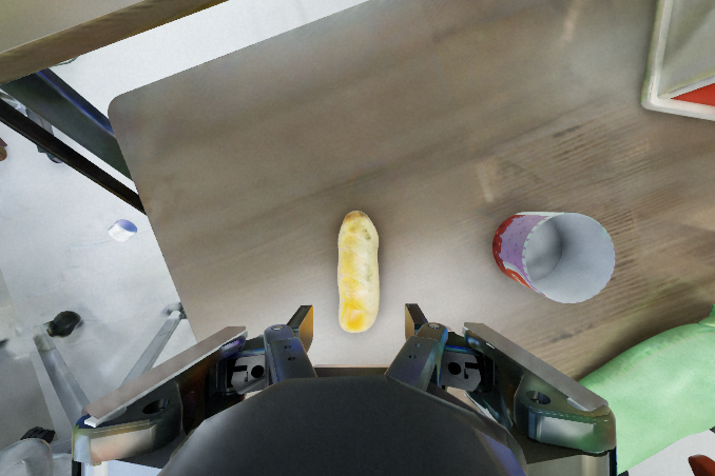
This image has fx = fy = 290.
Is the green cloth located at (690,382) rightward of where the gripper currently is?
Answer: yes
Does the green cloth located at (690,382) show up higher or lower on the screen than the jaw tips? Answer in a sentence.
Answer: In the photo, the green cloth located at (690,382) appears lower than the jaw tips.
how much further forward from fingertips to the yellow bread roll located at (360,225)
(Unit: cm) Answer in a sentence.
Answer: Looking down the gripper's axis, the fingertips are behind the yellow bread roll located at (360,225) by 5.1 centimeters.
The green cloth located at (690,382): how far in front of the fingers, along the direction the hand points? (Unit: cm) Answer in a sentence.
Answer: The along-axis distance from the fingertips to the green cloth located at (690,382) works out to 4.5 centimeters.
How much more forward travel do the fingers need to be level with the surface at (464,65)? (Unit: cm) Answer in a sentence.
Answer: The axial distance from the jaws to the surface at (464,65) is 7.2 centimeters.
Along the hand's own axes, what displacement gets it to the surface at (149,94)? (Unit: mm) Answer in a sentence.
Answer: Measured from the fingertips in gripper coordinates, the surface at (149,94) lies 185 millimeters left, 168 millimeters up and 70 millimeters forward.
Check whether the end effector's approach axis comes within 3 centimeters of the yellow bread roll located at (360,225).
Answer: no
